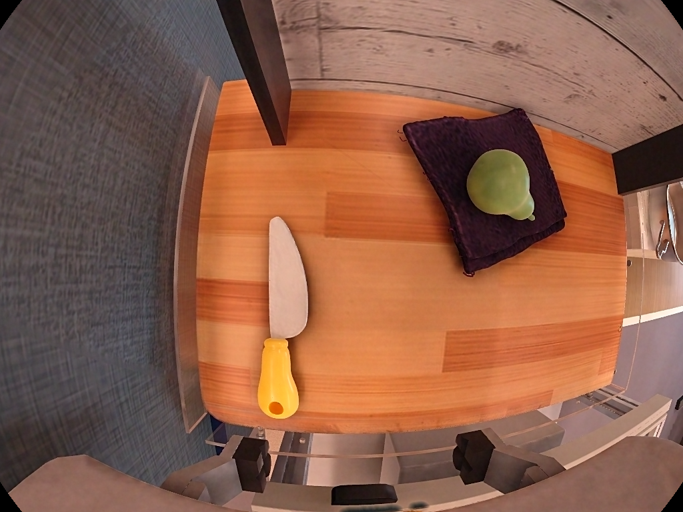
Give me the depth of the pear at (499, 177). 5.1 inches
Give me the depth of the toy knife at (279, 386). 6.2 inches
Give me the depth of the spot at pixel (241, 50). 3.2 inches
